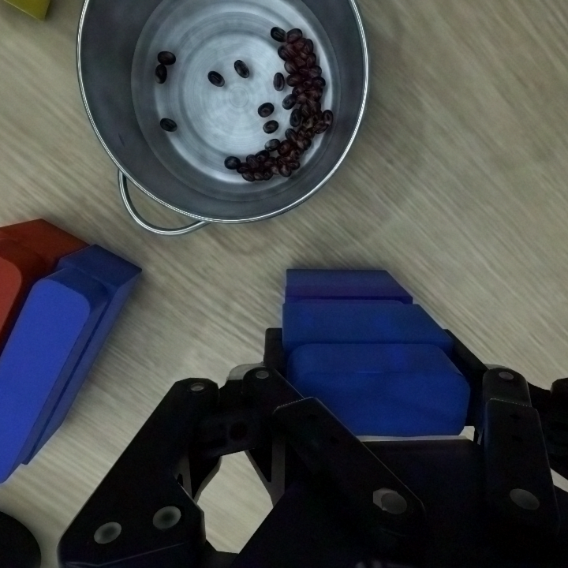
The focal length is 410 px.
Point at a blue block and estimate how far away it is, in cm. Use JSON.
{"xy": [65, 308], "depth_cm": 19.1}
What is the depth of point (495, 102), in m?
0.23
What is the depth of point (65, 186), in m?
0.23
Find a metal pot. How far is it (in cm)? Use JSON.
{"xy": [131, 129], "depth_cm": 20.4}
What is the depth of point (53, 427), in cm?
25.2
